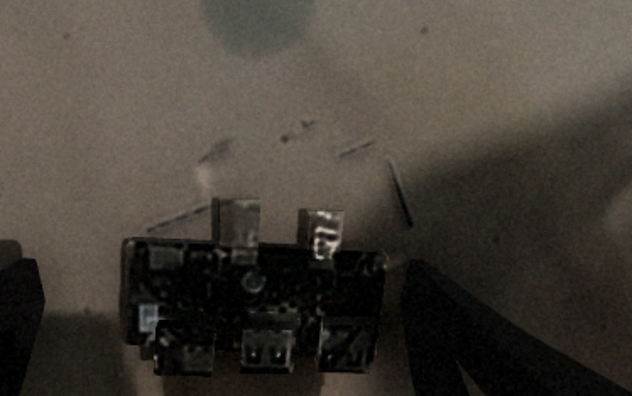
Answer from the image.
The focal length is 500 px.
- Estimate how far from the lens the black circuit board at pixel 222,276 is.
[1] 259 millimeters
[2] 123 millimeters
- 2
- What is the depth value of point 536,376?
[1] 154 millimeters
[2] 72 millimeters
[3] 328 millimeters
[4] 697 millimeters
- 2
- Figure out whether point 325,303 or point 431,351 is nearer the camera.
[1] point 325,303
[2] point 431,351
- 2
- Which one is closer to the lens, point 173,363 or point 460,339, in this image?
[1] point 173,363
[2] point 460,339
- 2
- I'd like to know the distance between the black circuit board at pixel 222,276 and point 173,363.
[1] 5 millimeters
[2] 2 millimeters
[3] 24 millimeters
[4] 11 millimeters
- 3
